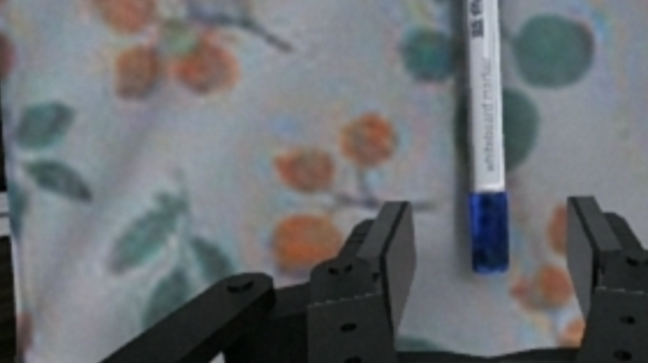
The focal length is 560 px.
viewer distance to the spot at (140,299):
269 mm
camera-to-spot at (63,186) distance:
276 mm
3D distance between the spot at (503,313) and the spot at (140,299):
154 mm
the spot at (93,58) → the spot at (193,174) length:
62 mm
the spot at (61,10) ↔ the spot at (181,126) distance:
68 mm
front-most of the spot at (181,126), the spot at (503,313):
The spot at (503,313)
